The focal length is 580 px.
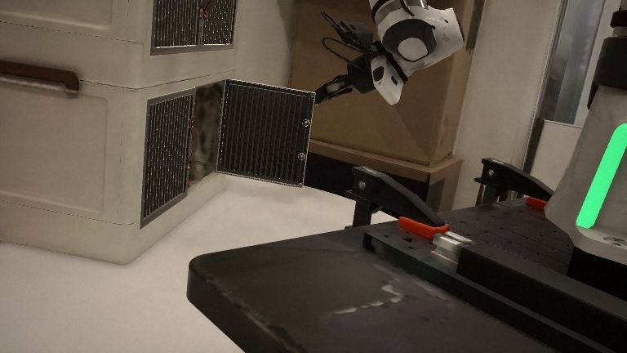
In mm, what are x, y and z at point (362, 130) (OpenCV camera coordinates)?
(156, -145, 1836)

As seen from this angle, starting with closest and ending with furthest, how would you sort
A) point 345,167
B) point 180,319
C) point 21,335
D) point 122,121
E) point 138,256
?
point 21,335 < point 180,319 < point 122,121 < point 138,256 < point 345,167

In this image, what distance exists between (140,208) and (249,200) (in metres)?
0.388

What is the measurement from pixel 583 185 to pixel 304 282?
20.7 cm

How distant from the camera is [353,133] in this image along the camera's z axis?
1.851 metres

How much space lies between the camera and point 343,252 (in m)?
0.463

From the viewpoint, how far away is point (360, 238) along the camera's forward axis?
49.8cm

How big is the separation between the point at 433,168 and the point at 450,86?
0.250m

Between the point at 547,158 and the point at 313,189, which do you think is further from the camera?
the point at 547,158

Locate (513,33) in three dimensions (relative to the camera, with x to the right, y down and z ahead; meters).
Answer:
(0.647, -0.462, 1.880)

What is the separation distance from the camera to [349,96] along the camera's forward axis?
73.26 inches

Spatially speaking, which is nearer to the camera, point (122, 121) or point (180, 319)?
point (180, 319)

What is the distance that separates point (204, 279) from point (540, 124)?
66.20 inches

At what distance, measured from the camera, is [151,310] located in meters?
0.766

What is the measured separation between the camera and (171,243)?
38.68 inches

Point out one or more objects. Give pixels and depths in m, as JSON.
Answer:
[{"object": "clamp", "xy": [375, 197], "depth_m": 0.521}]

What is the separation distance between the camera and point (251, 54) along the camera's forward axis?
1763mm

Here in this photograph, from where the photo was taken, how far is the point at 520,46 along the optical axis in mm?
1876
